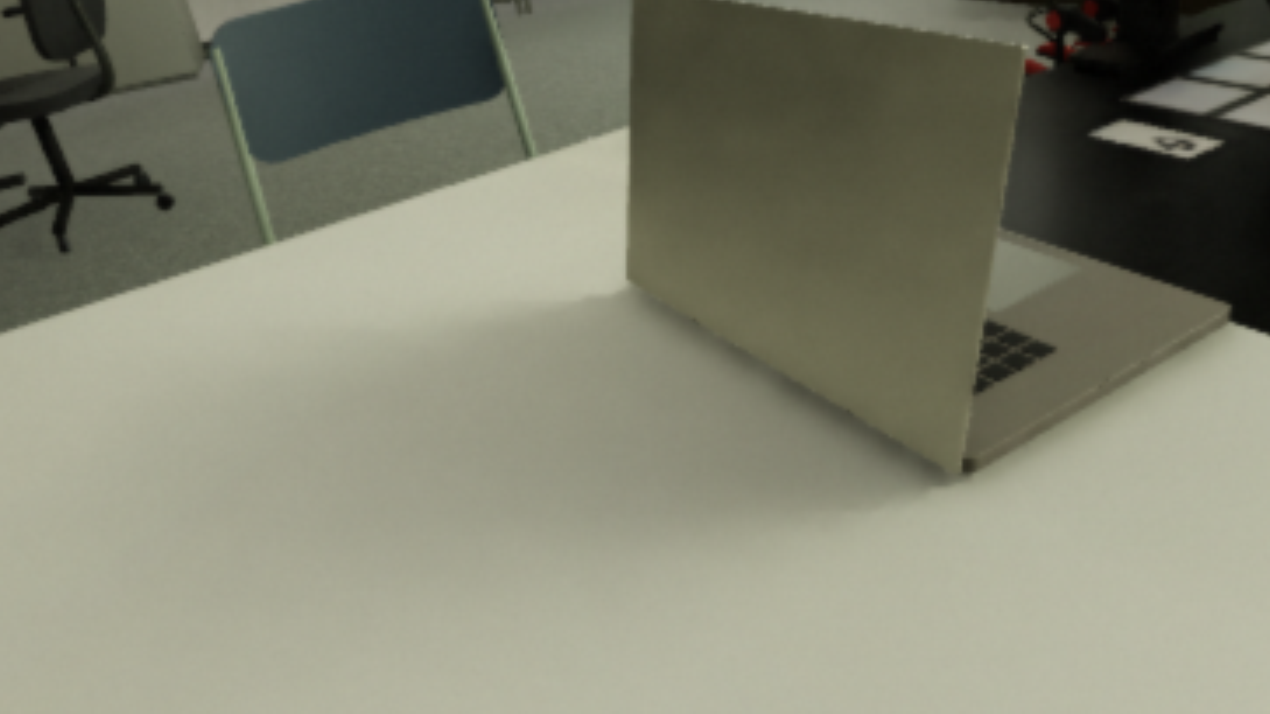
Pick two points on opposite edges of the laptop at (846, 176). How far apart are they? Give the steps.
Physical size ≈ 41.8 cm
Endpoints: (630, 48), (1161, 362)
Size in the image = √((1161 - 630)² + (362 - 48)²) = 617 px
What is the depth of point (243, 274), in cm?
100.4
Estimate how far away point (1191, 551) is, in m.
0.511
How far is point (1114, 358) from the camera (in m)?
0.644
